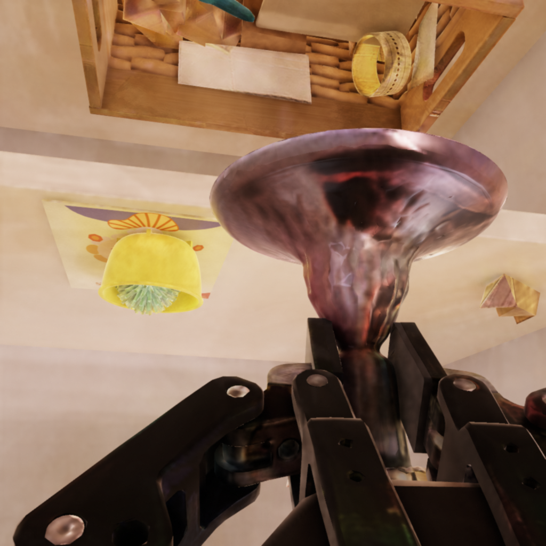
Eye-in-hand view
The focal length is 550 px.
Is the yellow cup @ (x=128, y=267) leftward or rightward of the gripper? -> Left
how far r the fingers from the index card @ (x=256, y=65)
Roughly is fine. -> ~0.39m
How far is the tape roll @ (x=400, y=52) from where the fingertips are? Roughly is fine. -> ~0.37m
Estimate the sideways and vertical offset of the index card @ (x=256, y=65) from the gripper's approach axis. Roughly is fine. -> 0.04m left, then 0.10m up
